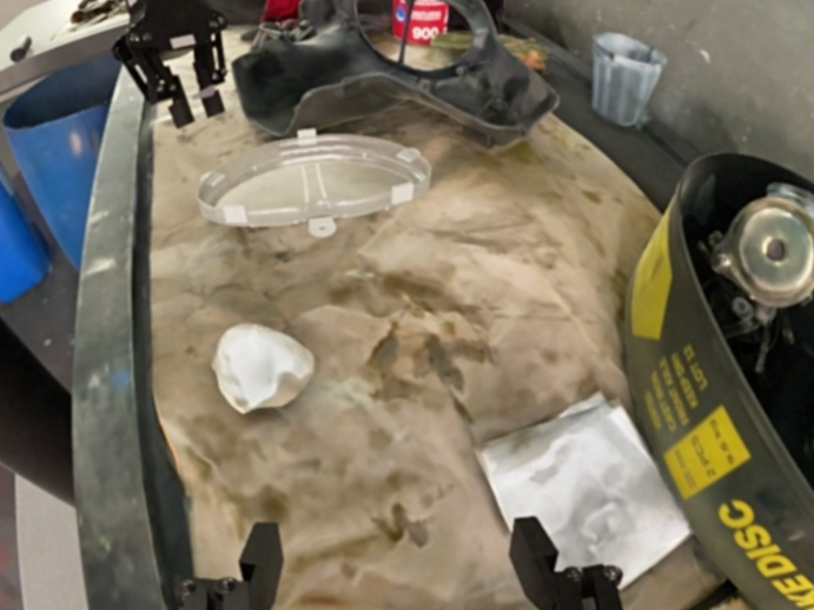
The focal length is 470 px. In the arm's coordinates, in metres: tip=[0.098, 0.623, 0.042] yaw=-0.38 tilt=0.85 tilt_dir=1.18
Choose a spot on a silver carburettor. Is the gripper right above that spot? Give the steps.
Silver carburettor: at (775, 246)
Spot straight below the gripper: (381, 579)
Gap right in the picture ≈ 0.238 m
Gap up in the picture ≈ 0.137 m
Picture right, in the arm's axes = (cos(yaw), sin(yaw)) = (cos(-0.38), sin(-0.38)) = (0.929, -0.371)
Picture up, in the arm's axes = (-sin(yaw), cos(yaw)) = (0.371, 0.929)
Move = gap right · picture right + gap up · picture up = 0.238 · (0.929, -0.371) + 0.137 · (0.371, 0.929) = (0.272, 0.039) m
New position = tip + move = (0.098, 0.623) + (0.272, 0.039) = (0.370, 0.662) m
Distance to move = √(0.272² + 0.039²) = 0.275 m
Lined up (within 0.02 m)? 0.275 ≥ 0.02, so no
